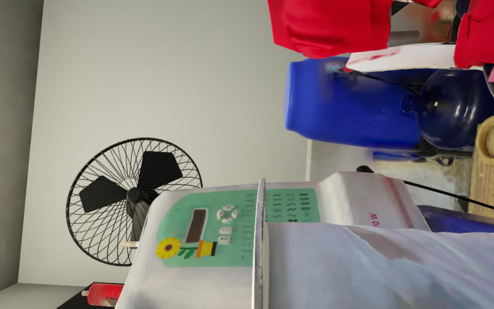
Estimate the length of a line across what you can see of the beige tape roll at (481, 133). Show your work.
Actual size ≈ 9.6 cm
Edge pixels: (484, 120), (484, 162)
Apparent size = 162 - 120 = 42 px
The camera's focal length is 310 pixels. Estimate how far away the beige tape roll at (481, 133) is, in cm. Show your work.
Distance = focal length * actual size / apparent size = 310 * 9.6 / 42 = 70.9 cm
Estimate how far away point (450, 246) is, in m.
0.105
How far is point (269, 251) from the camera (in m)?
0.098
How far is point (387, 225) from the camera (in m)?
0.292
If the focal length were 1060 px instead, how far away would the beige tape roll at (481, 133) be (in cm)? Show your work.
Distance = focal length * actual size / apparent size = 1060 * 9.6 / 42 = 242.3 cm
